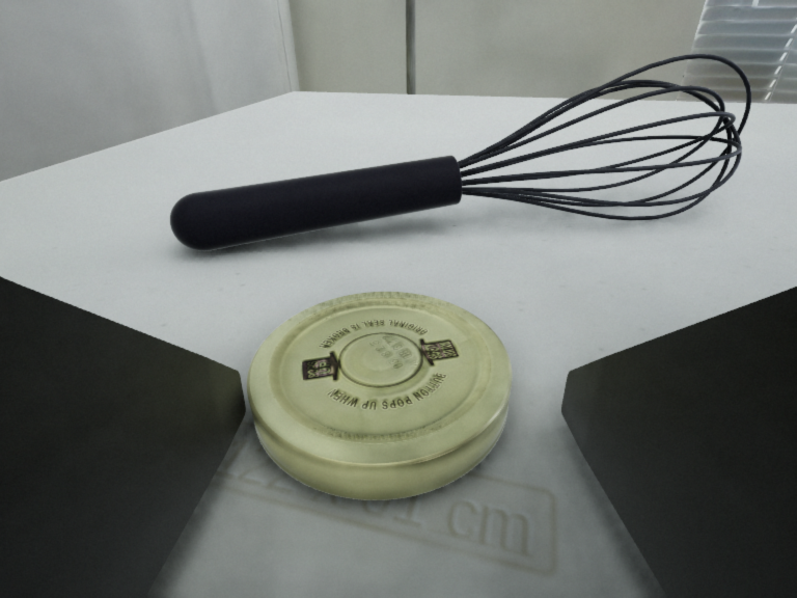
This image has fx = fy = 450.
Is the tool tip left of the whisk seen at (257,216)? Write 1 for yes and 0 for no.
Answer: 0
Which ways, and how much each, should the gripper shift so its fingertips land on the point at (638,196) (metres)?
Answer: right by 0.128 meters, up by 0.012 meters and forward by 0.156 meters
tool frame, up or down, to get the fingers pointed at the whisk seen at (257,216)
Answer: up
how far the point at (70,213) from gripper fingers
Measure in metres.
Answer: about 0.225 meters
